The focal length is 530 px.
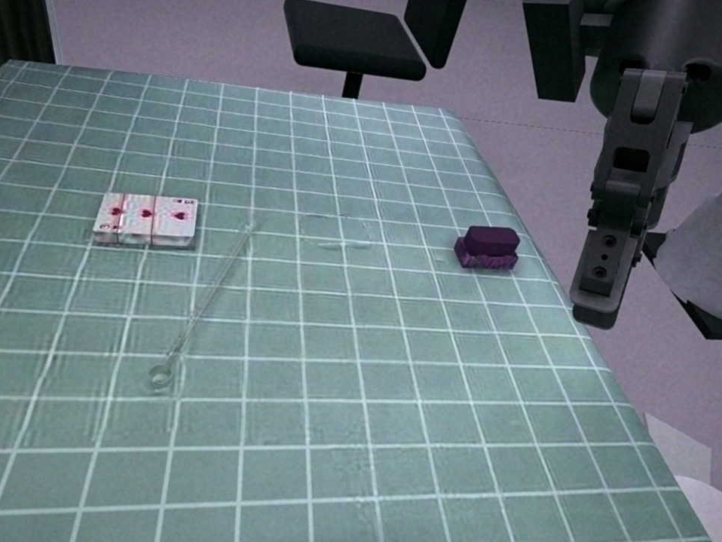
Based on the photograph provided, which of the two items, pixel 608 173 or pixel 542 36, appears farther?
pixel 542 36

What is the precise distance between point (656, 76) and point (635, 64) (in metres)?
0.059

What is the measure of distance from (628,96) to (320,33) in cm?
147.8

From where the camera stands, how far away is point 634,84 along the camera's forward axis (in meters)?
0.228

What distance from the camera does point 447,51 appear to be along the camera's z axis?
5.100 feet

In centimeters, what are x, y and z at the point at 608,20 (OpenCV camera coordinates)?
(14.3, -14.5, 30.3)

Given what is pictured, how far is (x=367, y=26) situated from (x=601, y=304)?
1.634 metres

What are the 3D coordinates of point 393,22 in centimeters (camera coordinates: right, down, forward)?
(10.7, -82.9, 175.4)

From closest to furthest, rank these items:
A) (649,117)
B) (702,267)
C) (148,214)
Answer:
(649,117), (148,214), (702,267)

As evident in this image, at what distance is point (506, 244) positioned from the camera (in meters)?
0.565

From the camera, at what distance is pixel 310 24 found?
1582mm

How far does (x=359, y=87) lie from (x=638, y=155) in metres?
1.471

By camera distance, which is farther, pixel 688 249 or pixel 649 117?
pixel 688 249

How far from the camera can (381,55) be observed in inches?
60.42

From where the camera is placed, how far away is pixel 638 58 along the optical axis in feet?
0.861

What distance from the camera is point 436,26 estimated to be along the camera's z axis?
1546mm

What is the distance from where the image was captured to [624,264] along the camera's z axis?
0.248 meters

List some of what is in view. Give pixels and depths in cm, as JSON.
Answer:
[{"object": "purple block", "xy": [491, 245], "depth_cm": 56.2}, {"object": "office chair", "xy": [358, 47], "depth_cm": 153.6}, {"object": "translucent utensil", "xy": [159, 375], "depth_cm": 40.9}]
